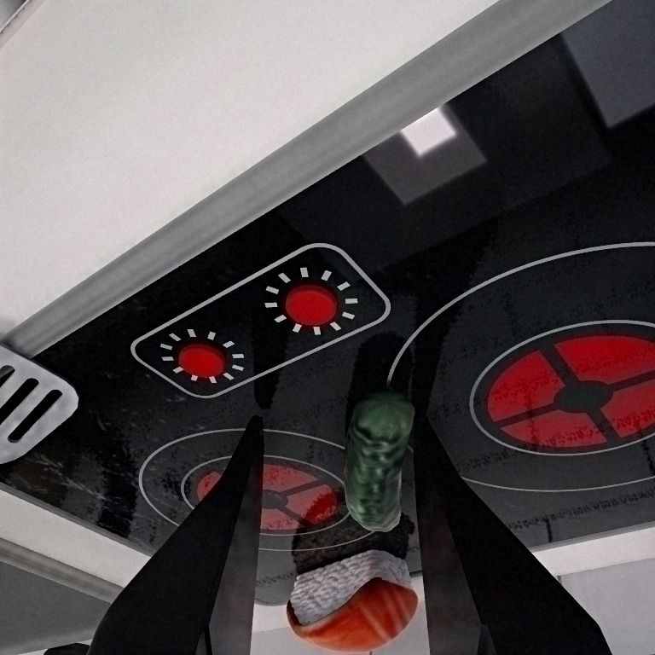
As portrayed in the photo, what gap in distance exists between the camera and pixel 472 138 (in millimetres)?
112

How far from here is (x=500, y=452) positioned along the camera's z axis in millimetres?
191

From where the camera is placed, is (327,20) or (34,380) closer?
(327,20)

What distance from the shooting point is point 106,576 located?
30.0 centimetres

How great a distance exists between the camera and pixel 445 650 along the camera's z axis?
144mm

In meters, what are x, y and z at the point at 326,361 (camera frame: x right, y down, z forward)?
(0.000, 0.009, 0.162)

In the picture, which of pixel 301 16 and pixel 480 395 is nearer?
pixel 301 16

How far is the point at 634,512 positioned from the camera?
21.5cm

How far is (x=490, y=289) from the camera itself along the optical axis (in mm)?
140

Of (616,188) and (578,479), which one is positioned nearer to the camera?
(616,188)

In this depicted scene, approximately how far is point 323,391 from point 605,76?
4.04 inches

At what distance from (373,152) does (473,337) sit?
2.27 inches

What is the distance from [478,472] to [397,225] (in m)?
0.10

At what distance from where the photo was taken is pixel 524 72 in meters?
0.10

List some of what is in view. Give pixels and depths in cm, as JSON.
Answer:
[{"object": "green cucumber", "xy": [372, 469], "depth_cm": 16.9}, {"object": "spatula", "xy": [66, 402], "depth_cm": 17.5}]

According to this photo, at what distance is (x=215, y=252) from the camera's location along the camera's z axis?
0.446 feet

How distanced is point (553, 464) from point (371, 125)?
131mm

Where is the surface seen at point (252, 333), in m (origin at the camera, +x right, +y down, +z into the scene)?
(-0.019, 0.001, 0.155)
